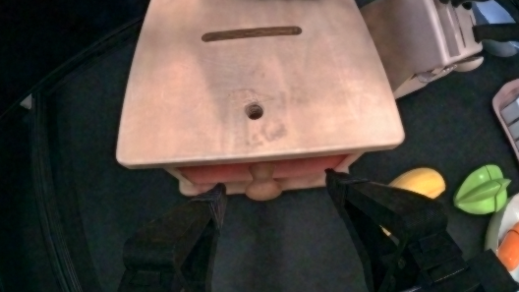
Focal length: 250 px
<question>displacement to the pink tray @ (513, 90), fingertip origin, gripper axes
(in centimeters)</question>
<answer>Right by 38.9 centimetres / up by 4.5 centimetres / forward by 11.2 centimetres</answer>
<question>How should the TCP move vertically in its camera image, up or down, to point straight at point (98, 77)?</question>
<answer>Up</answer>
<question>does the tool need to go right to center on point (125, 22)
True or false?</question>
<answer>False</answer>
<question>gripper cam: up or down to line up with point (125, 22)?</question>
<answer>Up</answer>
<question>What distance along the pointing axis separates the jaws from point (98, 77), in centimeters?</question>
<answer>16.3 centimetres</answer>
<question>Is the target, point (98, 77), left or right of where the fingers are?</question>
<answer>Left</answer>
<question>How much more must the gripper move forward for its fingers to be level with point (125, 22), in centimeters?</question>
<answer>21.0 centimetres</answer>
